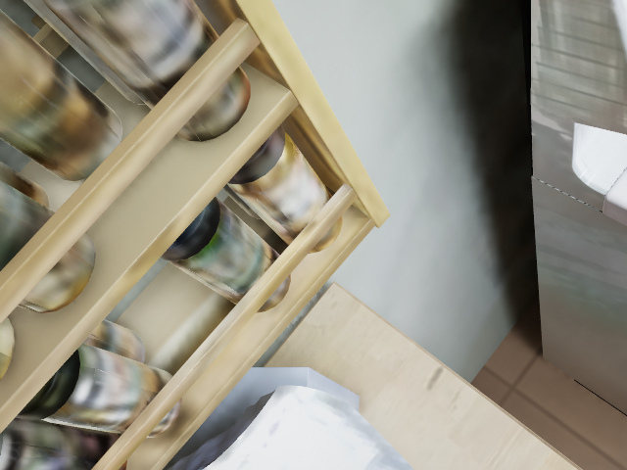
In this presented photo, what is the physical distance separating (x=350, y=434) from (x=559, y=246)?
428mm

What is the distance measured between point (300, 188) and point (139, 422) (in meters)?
0.15

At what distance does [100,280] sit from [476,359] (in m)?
1.16

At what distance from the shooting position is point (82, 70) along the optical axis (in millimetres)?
294

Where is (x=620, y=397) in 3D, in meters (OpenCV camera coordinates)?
(0.584, 0.309, 1.104)

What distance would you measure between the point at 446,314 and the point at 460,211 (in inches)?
9.69

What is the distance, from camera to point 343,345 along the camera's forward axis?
0.55 metres

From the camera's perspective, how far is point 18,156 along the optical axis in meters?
0.29

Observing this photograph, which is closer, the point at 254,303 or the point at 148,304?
the point at 254,303

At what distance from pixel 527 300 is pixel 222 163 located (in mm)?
1227

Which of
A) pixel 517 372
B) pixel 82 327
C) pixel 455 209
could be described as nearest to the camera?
pixel 82 327

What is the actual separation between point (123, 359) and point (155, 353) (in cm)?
5.8

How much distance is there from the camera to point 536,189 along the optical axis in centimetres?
59.6

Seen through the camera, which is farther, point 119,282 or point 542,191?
point 542,191

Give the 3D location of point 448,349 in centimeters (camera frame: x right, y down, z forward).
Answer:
(24.6, 20.9, 106.1)

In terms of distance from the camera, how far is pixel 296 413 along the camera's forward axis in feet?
1.18

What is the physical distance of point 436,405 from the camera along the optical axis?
0.50m

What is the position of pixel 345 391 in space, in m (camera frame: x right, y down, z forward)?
(0.027, 0.131, 0.487)

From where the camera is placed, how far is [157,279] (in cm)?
39.0

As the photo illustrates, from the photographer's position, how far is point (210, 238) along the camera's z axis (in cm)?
27.1

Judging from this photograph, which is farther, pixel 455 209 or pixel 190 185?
pixel 455 209

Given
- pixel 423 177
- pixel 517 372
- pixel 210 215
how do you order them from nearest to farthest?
pixel 210 215 → pixel 423 177 → pixel 517 372

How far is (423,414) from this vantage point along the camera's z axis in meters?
0.50
